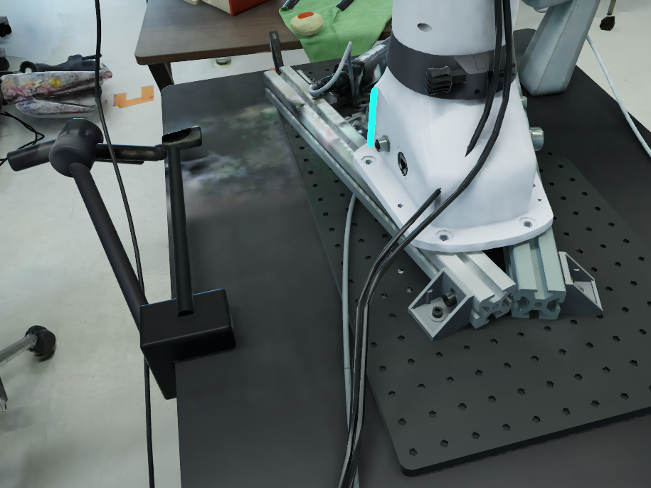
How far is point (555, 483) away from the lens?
43.5 cm

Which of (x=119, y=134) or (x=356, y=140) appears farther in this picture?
(x=119, y=134)

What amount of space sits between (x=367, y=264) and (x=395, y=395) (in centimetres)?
14.8

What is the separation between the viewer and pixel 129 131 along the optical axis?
6.985 ft

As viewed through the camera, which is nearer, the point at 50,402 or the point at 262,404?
the point at 262,404

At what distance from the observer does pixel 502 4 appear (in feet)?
1.573

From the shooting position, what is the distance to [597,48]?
7.654 ft

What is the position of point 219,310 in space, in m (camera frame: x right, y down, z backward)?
(-0.095, 0.060, -0.526)

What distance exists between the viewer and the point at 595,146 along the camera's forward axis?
0.718 meters

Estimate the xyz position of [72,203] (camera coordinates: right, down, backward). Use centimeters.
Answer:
(-79.9, -12.7, -185.3)

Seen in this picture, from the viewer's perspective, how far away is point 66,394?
1.357 m

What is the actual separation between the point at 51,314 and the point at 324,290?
3.939 feet

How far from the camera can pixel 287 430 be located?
47.6 cm

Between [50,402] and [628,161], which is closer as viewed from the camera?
[628,161]

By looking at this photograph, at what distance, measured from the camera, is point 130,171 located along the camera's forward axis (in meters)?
1.956

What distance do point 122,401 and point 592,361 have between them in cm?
111.7

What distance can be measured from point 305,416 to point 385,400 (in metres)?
0.068
